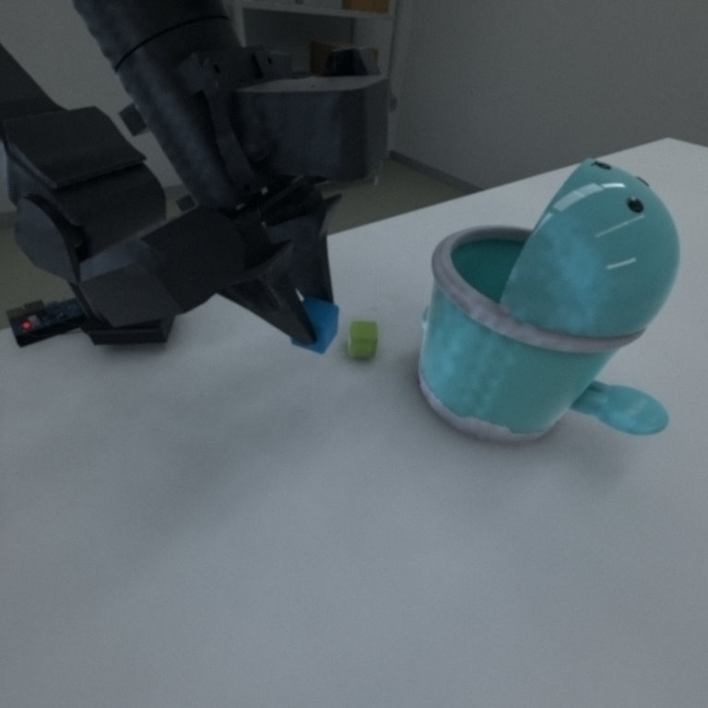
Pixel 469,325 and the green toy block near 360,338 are 120 mm apart.
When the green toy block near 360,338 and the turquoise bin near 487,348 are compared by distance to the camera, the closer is the turquoise bin.
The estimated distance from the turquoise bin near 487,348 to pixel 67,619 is 283 mm.
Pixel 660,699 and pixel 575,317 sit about 206 mm from each other.
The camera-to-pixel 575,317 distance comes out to 191 mm.
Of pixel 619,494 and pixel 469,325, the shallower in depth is pixel 469,325.
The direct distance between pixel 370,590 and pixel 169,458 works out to 165 mm.
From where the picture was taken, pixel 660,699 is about 184 mm away.
